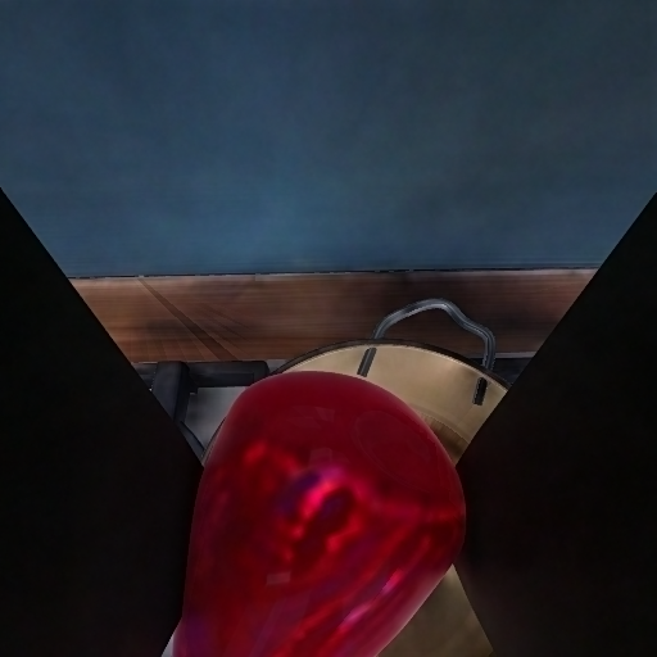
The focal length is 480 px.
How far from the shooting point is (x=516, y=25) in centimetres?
8.5

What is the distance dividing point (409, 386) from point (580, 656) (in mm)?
111

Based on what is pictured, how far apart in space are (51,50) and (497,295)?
0.19m

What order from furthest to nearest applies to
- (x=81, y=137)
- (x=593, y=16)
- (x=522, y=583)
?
(x=81, y=137), (x=593, y=16), (x=522, y=583)

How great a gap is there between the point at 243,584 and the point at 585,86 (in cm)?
10.9

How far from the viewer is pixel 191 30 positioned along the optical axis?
84 mm

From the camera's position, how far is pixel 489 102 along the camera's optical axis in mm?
101

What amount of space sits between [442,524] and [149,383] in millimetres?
147

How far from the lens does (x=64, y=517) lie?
3.7cm

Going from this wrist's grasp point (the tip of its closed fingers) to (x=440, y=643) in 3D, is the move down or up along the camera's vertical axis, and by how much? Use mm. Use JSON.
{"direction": "down", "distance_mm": 56}

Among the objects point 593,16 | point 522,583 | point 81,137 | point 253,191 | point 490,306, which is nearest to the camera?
point 522,583

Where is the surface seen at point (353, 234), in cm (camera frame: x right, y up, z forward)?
(0.8, 2.9, 14.8)

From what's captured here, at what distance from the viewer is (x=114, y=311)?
217 millimetres

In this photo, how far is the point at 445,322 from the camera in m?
0.21

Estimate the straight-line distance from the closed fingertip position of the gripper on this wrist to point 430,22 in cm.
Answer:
8.5

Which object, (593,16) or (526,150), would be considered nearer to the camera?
(593,16)

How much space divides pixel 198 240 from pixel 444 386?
8.7cm

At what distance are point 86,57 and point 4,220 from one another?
76mm

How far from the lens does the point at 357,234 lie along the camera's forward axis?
0.15m

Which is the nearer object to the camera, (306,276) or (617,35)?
(617,35)

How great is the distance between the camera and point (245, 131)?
0.11 metres

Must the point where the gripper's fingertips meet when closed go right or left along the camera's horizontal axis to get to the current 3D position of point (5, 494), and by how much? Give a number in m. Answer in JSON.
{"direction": "left", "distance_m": 0.020}

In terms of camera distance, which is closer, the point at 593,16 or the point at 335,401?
the point at 335,401

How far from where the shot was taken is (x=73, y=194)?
0.12 metres

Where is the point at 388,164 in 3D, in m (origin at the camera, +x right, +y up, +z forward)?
(0.015, 0.040, 0.119)

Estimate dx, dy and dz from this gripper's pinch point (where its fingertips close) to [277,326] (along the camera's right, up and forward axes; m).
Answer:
(-0.022, 0.030, 0.136)

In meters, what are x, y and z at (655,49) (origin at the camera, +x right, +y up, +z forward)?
(0.061, 0.052, 0.090)
